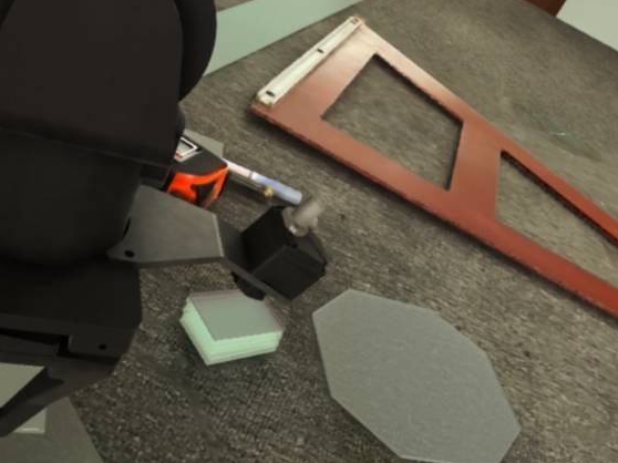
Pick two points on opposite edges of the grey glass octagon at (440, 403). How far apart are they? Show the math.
Physical size ~ 15.0 cm
Endpoints: (327, 302), (502, 458)
Size in pixels = sqrt((502 - 327)**2 + (458 - 302)**2) = 234 px
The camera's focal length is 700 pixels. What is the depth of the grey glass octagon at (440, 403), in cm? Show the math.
Depth = focal length * physical size / size in pixels = 700 * 15.0 / 234 = 44.9 cm
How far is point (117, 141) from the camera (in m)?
0.183
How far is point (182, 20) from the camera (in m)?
0.174
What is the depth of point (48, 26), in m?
0.159
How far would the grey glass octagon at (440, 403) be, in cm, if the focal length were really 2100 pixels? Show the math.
Depth = focal length * physical size / size in pixels = 2100 * 15.0 / 234 = 134.6 cm
